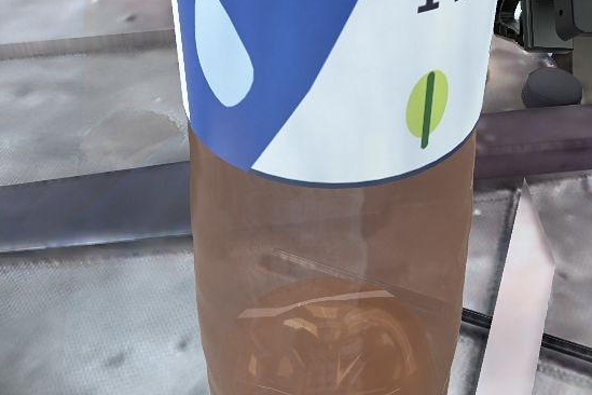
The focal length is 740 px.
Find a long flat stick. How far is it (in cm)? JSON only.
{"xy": [522, 262], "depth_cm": 30.4}
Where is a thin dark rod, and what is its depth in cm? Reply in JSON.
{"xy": [569, 346], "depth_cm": 28.0}
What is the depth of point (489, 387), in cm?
26.4
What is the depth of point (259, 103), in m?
0.139
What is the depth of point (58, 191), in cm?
32.6
